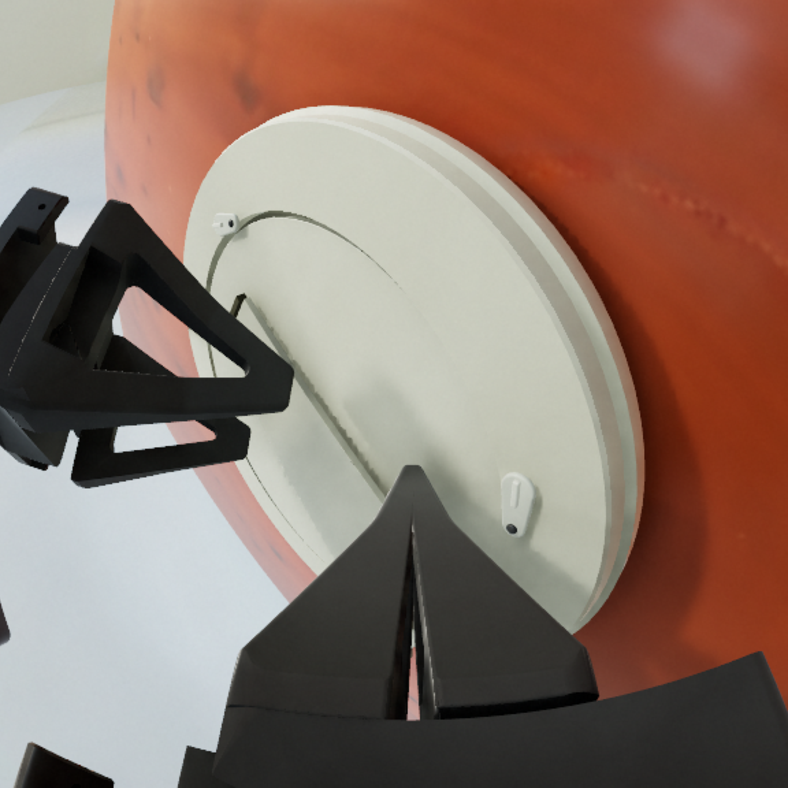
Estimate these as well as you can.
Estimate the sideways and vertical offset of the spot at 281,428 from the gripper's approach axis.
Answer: Left by 52 mm / down by 17 mm
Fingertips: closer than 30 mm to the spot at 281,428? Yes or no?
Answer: No
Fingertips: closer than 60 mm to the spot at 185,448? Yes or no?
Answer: No
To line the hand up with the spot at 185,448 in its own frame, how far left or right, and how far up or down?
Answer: Left by 93 mm / down by 21 mm
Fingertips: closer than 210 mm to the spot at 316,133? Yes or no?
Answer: Yes
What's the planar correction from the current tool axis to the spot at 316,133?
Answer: Left by 25 mm / up by 90 mm
